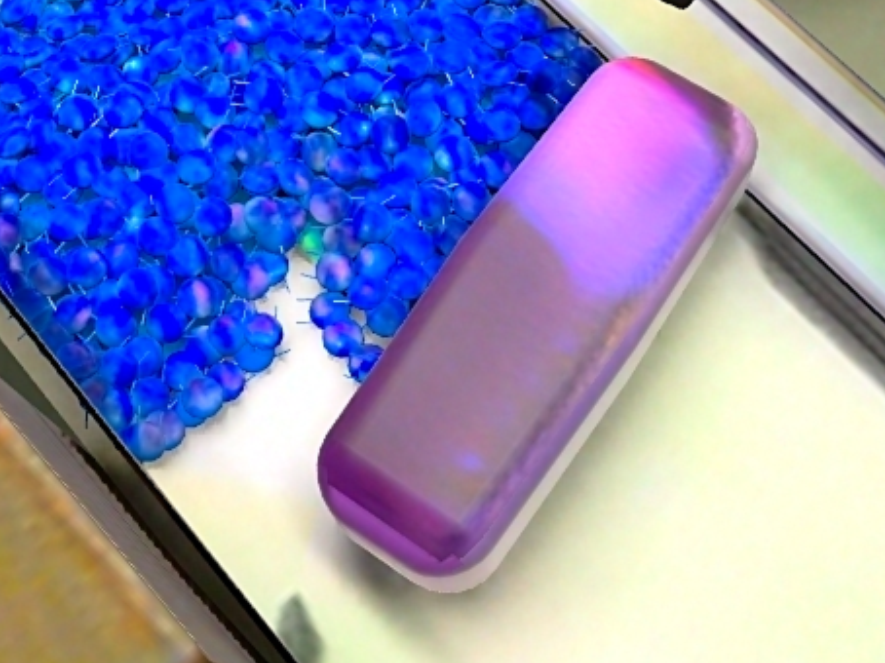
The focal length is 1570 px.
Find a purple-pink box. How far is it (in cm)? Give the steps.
Pixel: (607, 273)
Edge pixels: (375, 555), (697, 85)
Apparent size = √((697 − 375)² + (555 − 85)²) = 570 px
Real size ≈ 15.3 cm
Depth = focal length × real size ÷ apparent size = 1570 × 15.3 ÷ 570 = 42.1 cm
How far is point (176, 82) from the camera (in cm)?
46.4
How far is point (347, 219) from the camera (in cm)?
45.5
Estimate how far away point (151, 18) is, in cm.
48.2
